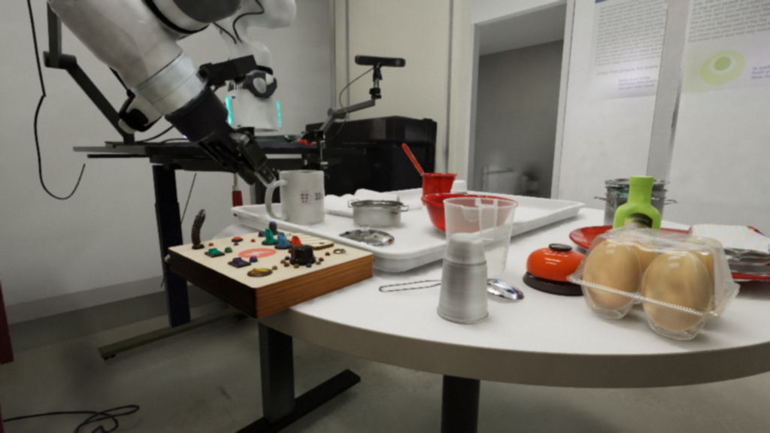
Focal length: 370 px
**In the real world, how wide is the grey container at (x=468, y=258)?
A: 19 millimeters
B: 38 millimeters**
B

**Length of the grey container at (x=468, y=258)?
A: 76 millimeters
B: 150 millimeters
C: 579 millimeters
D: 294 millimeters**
A

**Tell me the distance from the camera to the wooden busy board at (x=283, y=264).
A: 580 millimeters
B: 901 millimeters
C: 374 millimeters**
C

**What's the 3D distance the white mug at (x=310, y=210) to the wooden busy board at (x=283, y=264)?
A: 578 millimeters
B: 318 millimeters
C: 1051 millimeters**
B

